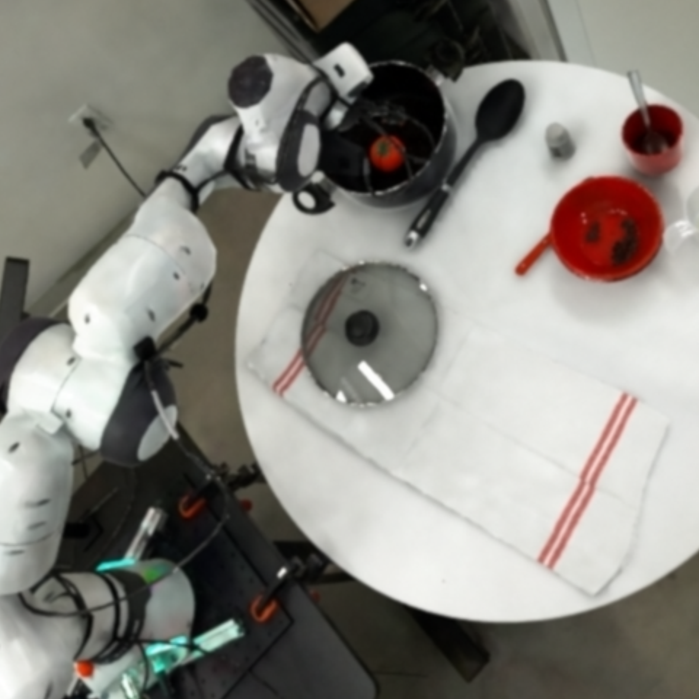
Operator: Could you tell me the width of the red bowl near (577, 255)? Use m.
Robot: 0.16 meters
